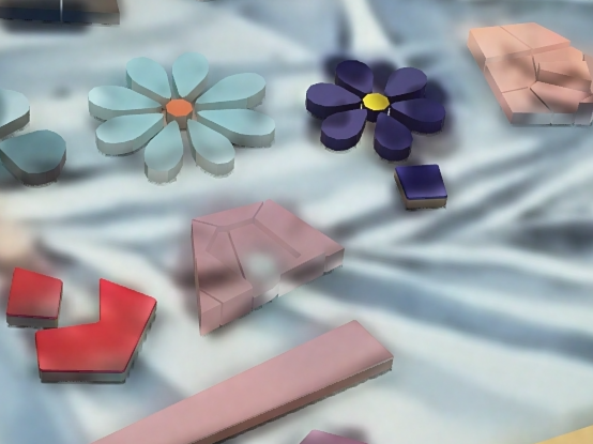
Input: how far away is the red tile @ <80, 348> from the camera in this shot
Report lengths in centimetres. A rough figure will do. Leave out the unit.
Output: 39
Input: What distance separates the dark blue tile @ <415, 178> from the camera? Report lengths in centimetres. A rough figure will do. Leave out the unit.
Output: 43
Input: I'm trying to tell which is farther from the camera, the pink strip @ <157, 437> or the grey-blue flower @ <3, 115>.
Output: grey-blue flower
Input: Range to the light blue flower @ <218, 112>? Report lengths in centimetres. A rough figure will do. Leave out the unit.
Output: 44
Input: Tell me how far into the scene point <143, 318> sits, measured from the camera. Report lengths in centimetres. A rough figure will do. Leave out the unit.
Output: 39
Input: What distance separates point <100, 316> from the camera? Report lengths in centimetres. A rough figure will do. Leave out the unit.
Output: 39
